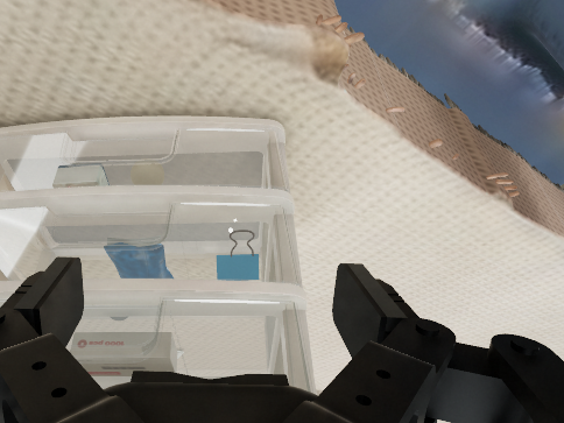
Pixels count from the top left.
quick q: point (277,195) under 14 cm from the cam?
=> Nope
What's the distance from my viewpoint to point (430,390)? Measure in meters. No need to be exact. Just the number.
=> 0.09
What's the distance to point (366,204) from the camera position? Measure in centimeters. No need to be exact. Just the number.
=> 38
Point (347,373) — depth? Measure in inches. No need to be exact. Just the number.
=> 3
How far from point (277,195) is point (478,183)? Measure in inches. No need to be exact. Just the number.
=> 8
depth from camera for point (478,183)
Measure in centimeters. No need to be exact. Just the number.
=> 38
